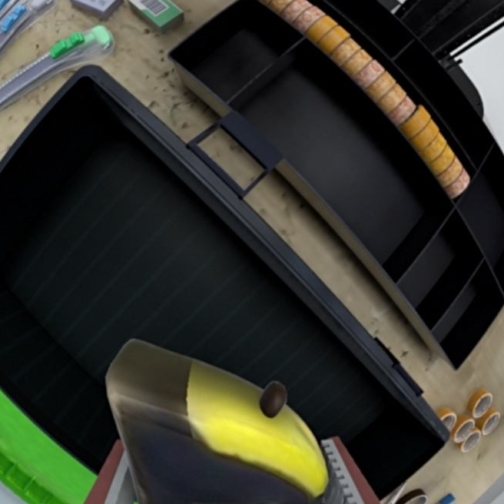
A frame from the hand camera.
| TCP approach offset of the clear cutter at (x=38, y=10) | 6 inches |
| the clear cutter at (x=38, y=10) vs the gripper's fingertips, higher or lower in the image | higher |
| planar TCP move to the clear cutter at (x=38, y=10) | left: 7 inches and up: 12 inches |
